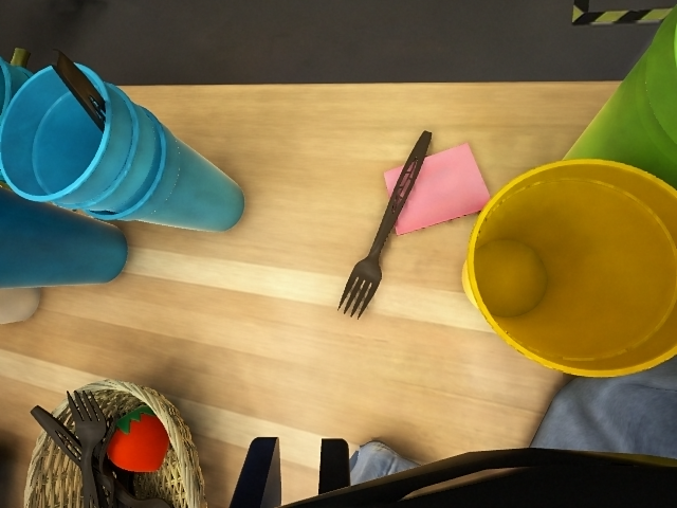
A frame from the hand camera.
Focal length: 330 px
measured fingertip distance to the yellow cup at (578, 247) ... 20 centimetres
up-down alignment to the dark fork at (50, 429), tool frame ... Down: 12 centimetres
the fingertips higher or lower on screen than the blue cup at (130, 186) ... Lower
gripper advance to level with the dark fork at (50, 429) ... 16 centimetres
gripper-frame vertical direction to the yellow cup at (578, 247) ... Up
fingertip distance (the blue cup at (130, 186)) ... 18 centimetres
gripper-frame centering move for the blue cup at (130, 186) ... Left: 11 centimetres / up: 7 centimetres
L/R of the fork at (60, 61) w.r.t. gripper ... Left
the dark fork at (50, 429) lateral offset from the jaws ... Left: 22 centimetres
